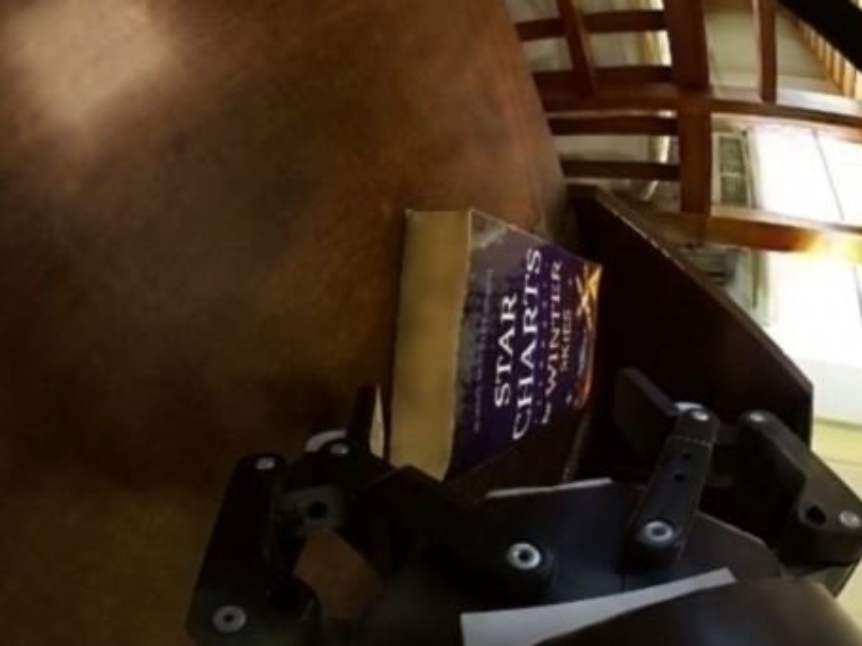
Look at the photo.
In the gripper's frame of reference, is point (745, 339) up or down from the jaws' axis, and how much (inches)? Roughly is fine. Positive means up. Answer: -2
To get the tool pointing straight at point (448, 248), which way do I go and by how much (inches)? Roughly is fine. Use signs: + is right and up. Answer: (-1, 2)
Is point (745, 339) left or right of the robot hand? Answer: right
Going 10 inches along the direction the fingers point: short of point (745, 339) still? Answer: no
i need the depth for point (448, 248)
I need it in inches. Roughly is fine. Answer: 6
